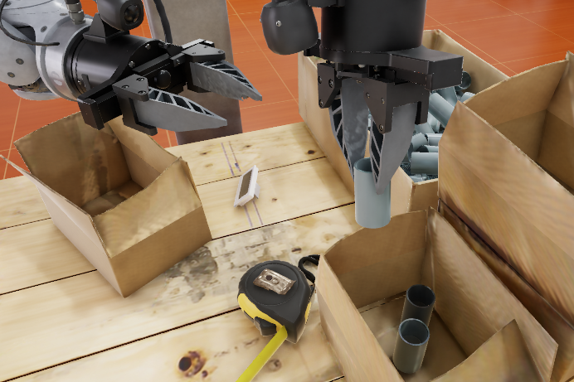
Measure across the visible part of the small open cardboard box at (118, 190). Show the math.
Real size: about 22.4 cm
Edge pixels: (61, 118), (176, 263)
Apparent size = sqrt((176 - 61)^2 + (263 - 118)^2) = 185 px
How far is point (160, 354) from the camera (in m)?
0.45
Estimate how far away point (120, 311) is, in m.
0.48
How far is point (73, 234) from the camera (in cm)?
52.2
